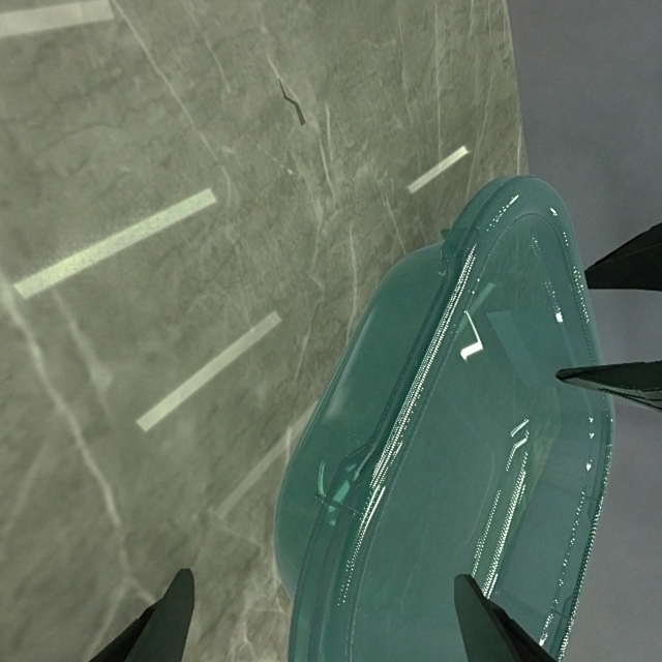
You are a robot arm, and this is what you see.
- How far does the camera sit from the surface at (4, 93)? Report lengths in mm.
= 109
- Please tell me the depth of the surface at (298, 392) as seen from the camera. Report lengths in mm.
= 197
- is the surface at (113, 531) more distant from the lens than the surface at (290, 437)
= No.
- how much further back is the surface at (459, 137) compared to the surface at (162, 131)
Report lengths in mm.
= 135
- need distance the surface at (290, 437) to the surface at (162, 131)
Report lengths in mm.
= 136
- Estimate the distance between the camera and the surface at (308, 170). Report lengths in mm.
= 185
